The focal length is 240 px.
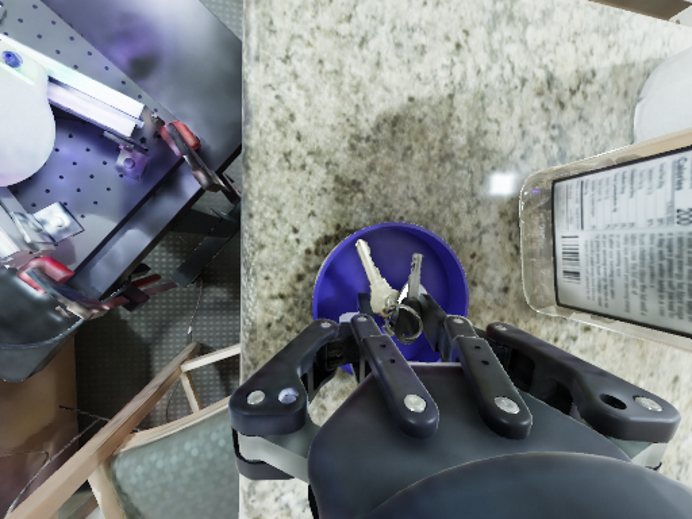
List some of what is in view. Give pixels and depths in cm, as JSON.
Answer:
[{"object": "keys", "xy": [383, 300], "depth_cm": 16.5}]

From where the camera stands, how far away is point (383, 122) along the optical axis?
0.595 feet

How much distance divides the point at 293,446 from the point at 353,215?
14.5 centimetres

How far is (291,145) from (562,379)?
0.632ft

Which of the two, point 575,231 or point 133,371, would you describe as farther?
point 133,371

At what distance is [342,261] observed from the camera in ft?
0.592

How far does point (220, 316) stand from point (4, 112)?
96.6 cm

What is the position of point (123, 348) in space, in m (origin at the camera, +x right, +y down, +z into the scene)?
(-0.955, 0.380, 1.030)

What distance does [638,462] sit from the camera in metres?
0.069

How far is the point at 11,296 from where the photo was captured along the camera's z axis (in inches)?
13.28

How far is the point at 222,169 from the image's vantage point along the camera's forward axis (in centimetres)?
38.3

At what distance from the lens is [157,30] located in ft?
1.139

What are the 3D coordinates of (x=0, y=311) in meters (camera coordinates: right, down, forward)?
(-0.484, 0.073, 0.336)

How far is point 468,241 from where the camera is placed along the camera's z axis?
20.0 centimetres

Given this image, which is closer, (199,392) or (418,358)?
(418,358)

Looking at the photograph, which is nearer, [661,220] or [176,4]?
[661,220]

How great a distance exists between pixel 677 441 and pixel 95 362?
5.335 ft

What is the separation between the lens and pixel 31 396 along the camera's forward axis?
2.497 feet
